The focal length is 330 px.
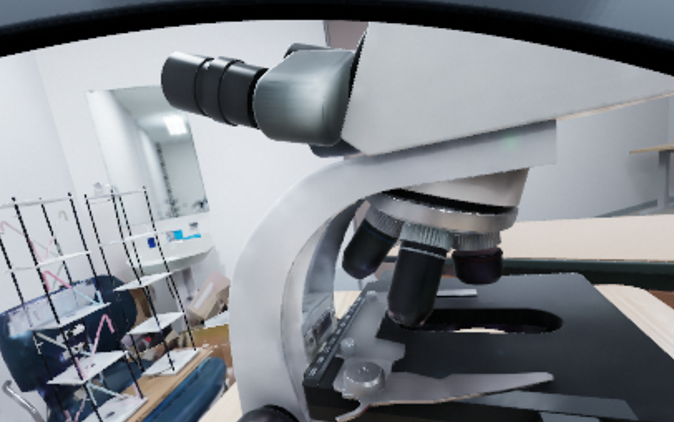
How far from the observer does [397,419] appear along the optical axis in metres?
0.129

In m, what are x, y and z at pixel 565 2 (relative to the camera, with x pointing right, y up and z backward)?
(0.009, 0.008, -0.016)

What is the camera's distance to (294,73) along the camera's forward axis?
0.146 m

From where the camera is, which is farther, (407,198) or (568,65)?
(407,198)

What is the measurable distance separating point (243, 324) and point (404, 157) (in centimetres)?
13.4

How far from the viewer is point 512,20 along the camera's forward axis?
0.016 m

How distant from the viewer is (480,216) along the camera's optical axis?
5.79 inches

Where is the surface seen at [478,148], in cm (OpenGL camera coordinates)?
(5.3, 2.2, -13.8)

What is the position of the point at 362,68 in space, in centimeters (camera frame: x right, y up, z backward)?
(0.8, 5.6, -14.4)

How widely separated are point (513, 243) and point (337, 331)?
91.5 cm

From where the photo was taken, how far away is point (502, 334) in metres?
0.165

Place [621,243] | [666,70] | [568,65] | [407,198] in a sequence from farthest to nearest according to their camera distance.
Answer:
[621,243], [407,198], [568,65], [666,70]

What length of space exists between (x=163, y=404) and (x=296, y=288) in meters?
1.062

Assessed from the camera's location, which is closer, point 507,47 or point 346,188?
point 507,47

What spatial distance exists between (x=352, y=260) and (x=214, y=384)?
1094mm

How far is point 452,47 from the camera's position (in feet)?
0.437

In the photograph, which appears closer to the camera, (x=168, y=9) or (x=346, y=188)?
(x=168, y=9)

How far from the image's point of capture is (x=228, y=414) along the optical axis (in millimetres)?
392

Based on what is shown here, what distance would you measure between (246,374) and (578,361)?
6.76 inches

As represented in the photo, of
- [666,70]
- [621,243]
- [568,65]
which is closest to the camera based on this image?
[666,70]

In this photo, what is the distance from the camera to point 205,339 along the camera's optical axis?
1.271m

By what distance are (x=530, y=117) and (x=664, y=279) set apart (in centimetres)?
80.5

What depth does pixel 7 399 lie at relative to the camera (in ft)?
3.015
